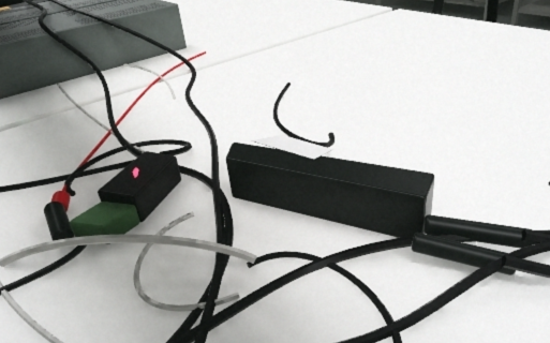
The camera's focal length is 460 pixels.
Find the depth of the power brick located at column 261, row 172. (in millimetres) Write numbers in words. two hundred seventy-six millimetres
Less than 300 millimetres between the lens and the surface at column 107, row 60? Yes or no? no
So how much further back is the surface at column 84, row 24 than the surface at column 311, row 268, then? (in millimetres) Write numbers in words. three hundred seven millimetres
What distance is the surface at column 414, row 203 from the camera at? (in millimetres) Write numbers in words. two hundred thirty-four millimetres
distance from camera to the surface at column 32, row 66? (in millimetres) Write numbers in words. five hundred twenty-one millimetres
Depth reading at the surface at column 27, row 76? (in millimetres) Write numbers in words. five hundred twenty-two millimetres
